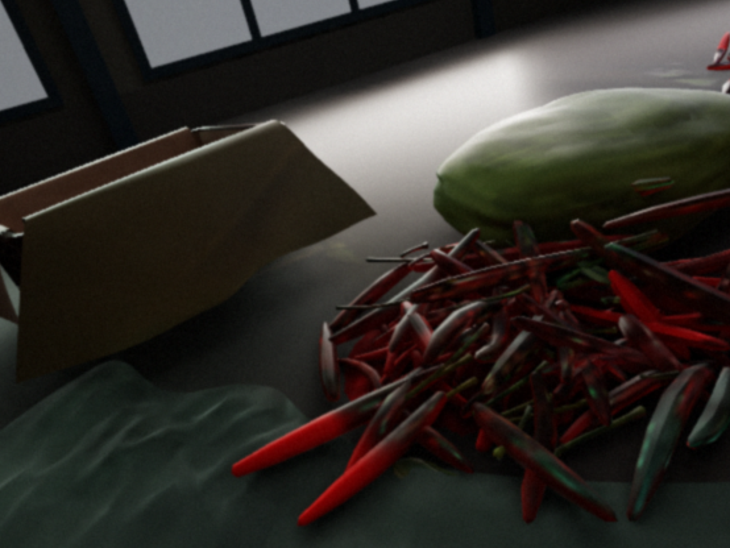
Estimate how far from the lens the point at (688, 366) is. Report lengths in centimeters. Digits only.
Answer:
44.7
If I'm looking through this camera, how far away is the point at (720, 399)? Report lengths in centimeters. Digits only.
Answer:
41.0
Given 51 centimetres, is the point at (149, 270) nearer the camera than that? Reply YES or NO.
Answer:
NO
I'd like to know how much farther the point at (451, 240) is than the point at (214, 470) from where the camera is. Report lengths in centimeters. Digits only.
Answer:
31.8
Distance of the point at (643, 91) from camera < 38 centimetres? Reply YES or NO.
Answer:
NO
